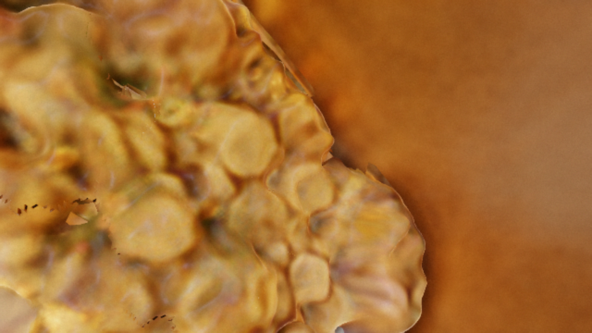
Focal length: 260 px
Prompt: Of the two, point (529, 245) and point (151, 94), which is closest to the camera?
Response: point (529, 245)

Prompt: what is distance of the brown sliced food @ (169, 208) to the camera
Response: 0.093 m

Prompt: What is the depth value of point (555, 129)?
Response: 0.074 m

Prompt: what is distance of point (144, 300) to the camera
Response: 0.095 m

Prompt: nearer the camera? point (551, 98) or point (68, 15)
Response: point (551, 98)

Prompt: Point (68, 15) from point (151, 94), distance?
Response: 0.037 m

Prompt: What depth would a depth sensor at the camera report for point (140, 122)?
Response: 0.105 m

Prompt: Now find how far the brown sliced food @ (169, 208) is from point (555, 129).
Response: 0.121 m

